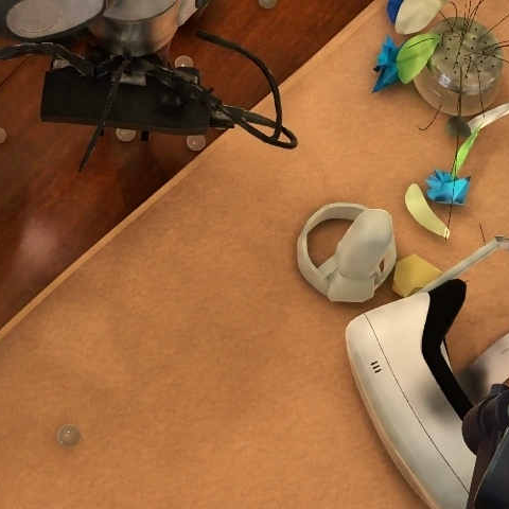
The true width of the vr controller at (364, 241) is 9 centimeters.
Looking at the white vr headset at (389, 389) and the artificial flowers at (446, 81), what sits nearer the lens is the white vr headset.
